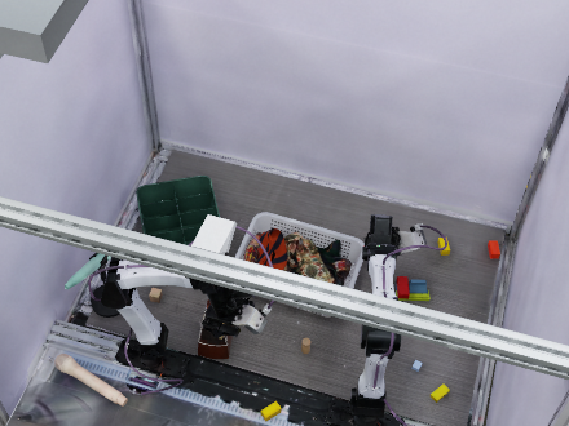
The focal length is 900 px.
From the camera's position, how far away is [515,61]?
235.2cm

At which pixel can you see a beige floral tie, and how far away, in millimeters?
[307, 258], 2671 millimeters

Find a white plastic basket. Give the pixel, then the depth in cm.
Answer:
(356, 244), 266.3 cm

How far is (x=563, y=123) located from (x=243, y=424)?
1.159 metres

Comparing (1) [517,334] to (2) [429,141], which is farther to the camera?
(2) [429,141]

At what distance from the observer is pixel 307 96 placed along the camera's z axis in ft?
8.767

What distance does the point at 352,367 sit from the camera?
2.529 m

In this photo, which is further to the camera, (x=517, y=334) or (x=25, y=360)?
(x=25, y=360)

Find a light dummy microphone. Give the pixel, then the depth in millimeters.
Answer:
(96, 384), 2438 millimeters

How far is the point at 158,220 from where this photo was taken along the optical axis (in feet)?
9.022

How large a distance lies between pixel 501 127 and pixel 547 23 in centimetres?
38.8

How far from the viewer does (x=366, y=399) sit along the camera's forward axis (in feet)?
7.538

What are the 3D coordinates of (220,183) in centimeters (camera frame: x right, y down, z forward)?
(-20.6, -9.4, 291.1)

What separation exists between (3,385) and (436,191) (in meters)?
1.405

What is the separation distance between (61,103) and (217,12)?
0.528m

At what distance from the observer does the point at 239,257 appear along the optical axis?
2622 millimetres

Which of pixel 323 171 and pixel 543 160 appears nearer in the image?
pixel 543 160

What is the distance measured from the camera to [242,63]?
2644 millimetres

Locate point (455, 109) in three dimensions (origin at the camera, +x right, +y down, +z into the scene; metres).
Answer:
(0.478, -0.291, 2.543)

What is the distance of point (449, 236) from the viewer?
2802 millimetres
